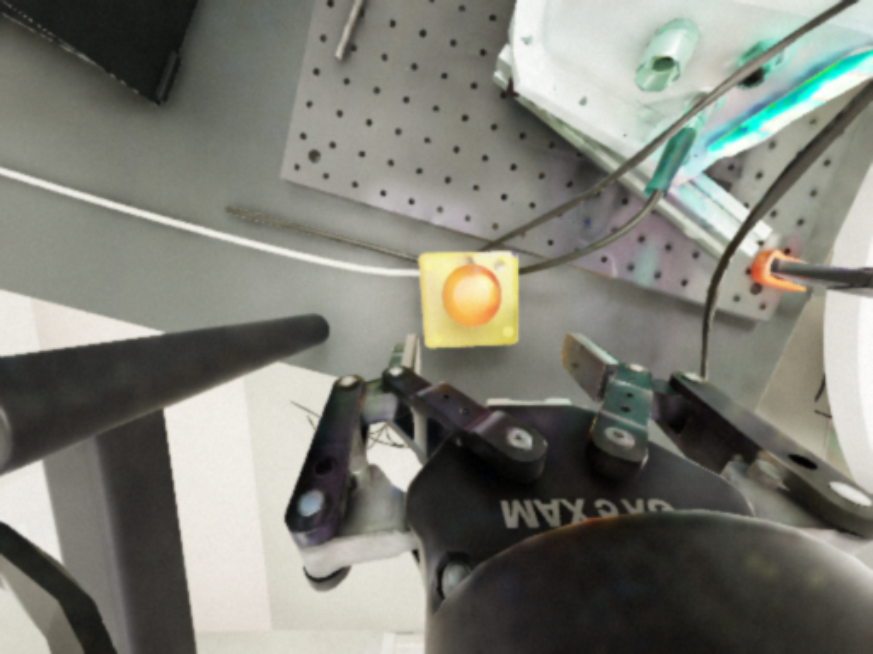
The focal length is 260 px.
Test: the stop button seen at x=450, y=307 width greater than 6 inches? No
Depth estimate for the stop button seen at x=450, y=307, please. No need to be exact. 6 inches
